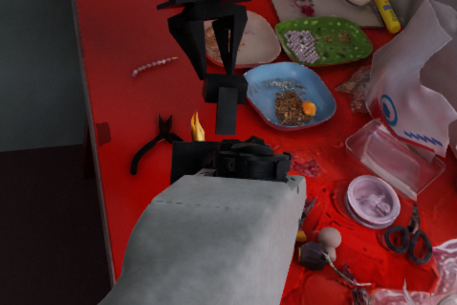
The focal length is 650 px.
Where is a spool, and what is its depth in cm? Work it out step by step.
Pixel: (364, 198)
Edges: (349, 187), (395, 218)
Apparent span = sqrt((395 - 349)^2 + (218 - 187)^2) = 55 px
Real span: about 7.6 cm
Distance = focal length * real span / apparent span = 650 * 7.6 / 55 = 89.8 cm
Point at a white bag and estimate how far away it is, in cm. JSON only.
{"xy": [419, 119], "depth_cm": 91.7}
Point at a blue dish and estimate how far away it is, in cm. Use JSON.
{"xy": [267, 73], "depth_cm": 103.1}
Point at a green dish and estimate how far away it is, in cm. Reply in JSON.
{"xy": [318, 26], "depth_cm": 117.2}
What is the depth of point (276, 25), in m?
1.119
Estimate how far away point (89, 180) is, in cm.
168.9
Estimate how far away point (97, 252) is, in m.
1.547
